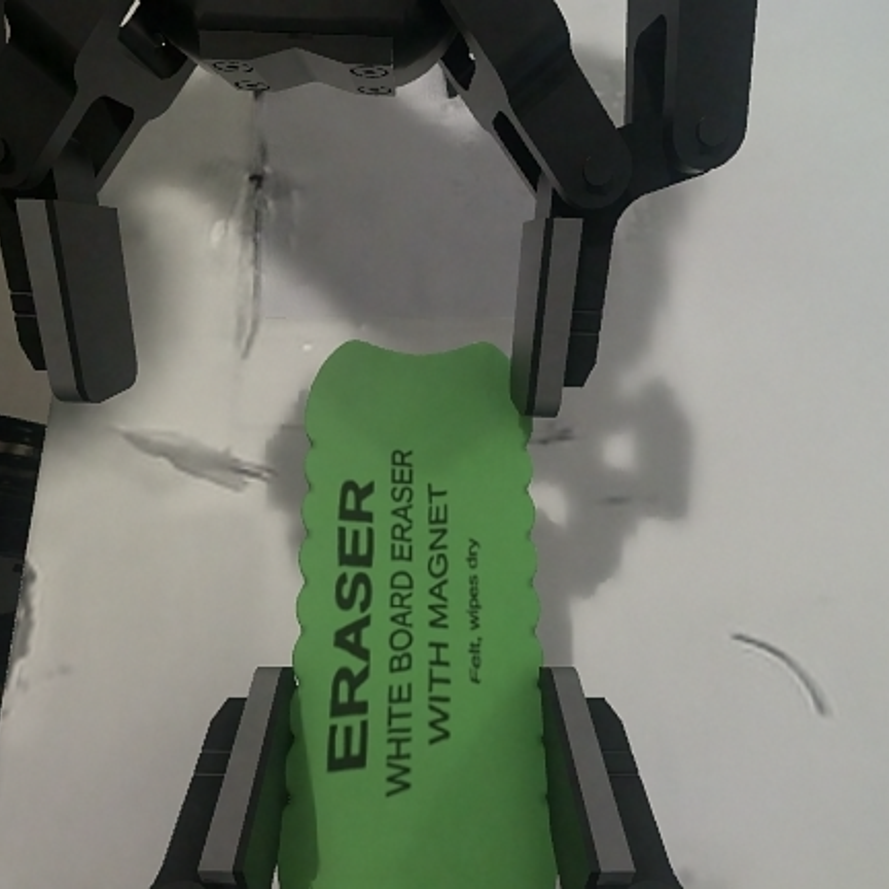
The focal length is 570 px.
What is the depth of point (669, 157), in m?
0.098
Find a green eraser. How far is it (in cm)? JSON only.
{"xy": [402, 799], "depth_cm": 10.9}
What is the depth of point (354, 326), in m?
0.242
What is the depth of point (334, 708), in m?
0.114
